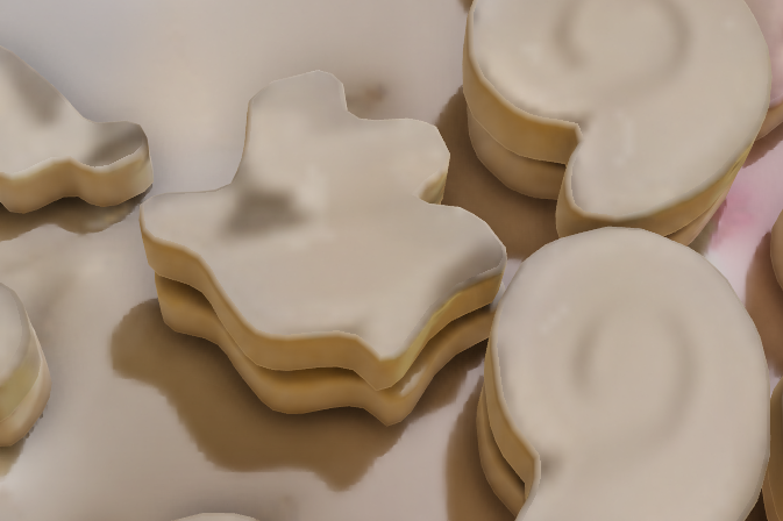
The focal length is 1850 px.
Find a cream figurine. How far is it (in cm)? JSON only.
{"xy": [377, 245], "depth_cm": 36.5}
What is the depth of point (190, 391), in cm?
39.2
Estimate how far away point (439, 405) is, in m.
0.394
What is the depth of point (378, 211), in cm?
36.8
